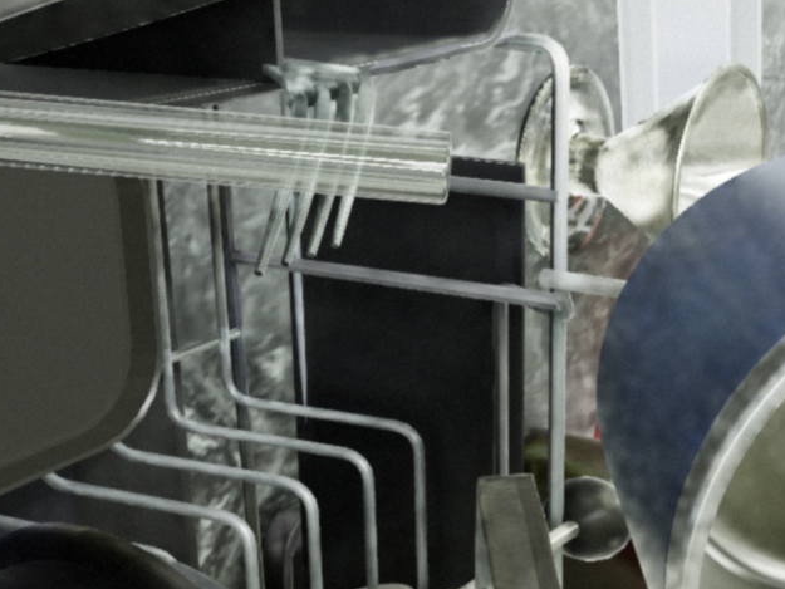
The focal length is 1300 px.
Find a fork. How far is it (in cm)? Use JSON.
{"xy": [305, 78], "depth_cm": 22.1}
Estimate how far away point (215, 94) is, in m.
0.224
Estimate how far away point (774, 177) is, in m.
0.215
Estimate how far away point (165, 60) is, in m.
0.245
